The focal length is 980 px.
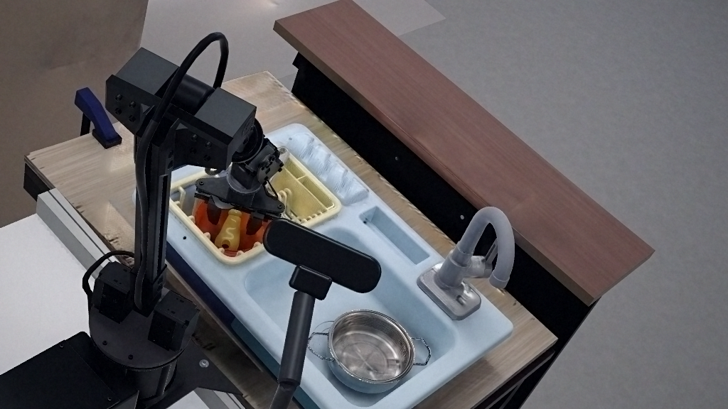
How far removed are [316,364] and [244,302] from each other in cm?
11.4

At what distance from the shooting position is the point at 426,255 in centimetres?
118.1

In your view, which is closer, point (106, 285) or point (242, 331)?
point (106, 285)

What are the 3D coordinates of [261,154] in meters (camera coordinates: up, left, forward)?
(0.050, 0.102, 0.971)

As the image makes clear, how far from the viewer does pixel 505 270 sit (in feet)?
3.353

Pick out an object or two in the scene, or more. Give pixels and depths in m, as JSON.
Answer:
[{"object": "grey faucet", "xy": [473, 265], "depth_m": 1.132}, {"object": "silver metal pot", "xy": [376, 342], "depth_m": 1.135}]

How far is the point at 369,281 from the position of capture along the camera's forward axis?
0.704m

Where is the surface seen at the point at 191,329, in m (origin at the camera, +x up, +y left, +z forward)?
(-0.119, 0.164, 0.931)

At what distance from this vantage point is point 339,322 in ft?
3.617

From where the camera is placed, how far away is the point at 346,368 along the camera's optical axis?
1059 mm

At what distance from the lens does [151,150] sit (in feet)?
2.388

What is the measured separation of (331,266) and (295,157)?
0.539 meters

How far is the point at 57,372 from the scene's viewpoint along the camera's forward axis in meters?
0.920

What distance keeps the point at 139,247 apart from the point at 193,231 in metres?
0.252

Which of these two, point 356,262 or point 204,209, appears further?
point 204,209

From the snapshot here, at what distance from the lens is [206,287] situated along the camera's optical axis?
1.103m

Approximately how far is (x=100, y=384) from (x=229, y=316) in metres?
0.199

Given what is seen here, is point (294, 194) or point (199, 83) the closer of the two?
point (199, 83)
